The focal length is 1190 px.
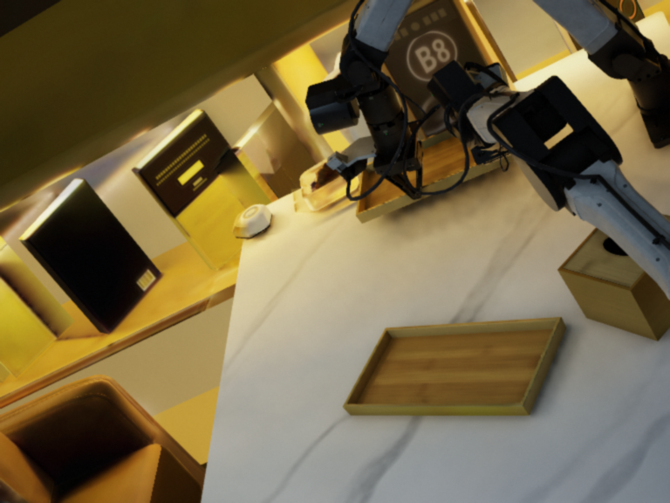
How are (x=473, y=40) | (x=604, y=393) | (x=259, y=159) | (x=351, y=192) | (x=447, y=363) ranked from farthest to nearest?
(x=259, y=159), (x=351, y=192), (x=473, y=40), (x=447, y=363), (x=604, y=393)

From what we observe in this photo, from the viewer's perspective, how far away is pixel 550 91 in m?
1.325

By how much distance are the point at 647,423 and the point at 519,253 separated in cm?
40.5

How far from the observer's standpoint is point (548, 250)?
5.238 ft

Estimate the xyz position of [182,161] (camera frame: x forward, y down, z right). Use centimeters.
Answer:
(224.8, -17.1, -28.8)

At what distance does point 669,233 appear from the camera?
120.9cm

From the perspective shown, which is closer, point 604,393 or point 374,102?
point 604,393

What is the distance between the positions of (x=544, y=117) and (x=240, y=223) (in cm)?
85.2

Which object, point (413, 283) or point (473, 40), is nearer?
point (413, 283)

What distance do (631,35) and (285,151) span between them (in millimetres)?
796

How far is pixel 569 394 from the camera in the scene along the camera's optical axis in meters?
1.370

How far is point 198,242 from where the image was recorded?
2302 millimetres

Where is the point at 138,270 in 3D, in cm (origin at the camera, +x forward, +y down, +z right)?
(241.9, 3.8, -40.0)

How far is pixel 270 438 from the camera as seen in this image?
1619 mm

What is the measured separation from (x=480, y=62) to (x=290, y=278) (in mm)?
459

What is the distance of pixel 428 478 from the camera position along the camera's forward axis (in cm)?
139.1

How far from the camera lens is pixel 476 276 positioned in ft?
5.382
